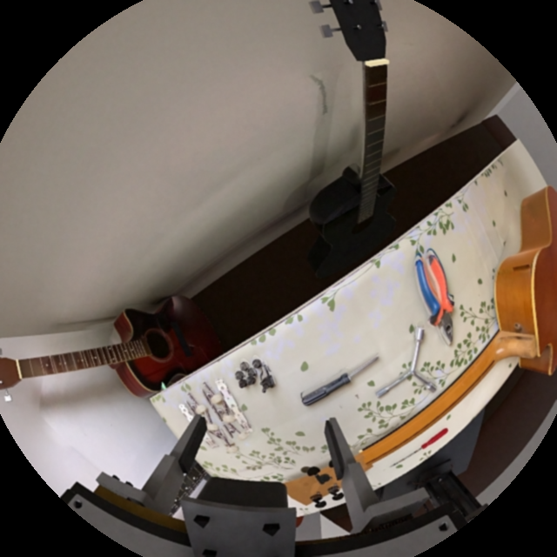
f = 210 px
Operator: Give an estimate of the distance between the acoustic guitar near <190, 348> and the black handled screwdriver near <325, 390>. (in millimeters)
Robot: ~652 millimeters
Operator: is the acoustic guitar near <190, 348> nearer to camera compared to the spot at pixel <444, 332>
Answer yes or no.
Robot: No.
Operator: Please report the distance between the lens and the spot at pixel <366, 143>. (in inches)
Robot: 12.3 inches.
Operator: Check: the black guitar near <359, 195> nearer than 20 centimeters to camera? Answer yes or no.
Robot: No.
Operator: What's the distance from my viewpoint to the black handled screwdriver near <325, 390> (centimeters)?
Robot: 28.1 centimeters from the camera.
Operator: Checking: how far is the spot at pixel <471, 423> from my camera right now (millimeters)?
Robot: Looks like 491 millimeters.
